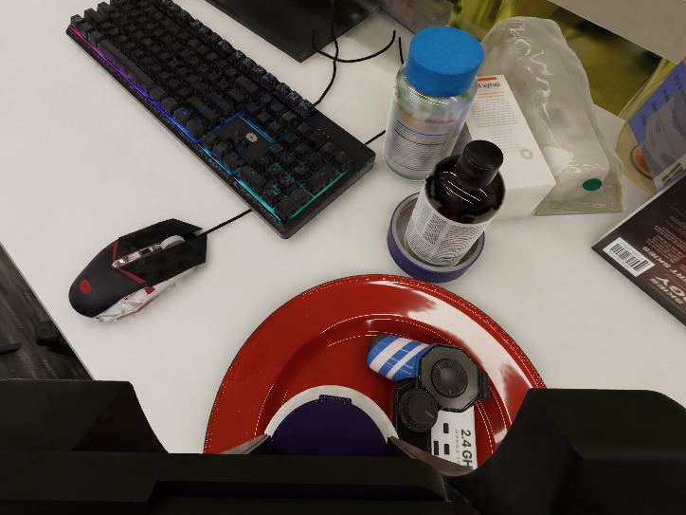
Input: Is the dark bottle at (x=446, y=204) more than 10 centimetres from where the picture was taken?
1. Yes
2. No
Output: 1
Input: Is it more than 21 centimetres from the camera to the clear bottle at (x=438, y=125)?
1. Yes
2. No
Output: 1
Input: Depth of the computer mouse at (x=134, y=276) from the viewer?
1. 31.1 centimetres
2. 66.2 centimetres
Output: 1
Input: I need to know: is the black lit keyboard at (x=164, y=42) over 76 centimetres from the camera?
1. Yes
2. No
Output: 2
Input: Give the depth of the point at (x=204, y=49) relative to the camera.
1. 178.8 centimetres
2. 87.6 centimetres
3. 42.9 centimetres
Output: 3
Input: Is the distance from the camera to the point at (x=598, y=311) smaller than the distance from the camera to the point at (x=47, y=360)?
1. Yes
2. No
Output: 1
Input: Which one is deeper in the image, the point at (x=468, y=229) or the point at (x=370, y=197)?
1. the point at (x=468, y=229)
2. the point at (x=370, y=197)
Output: 2
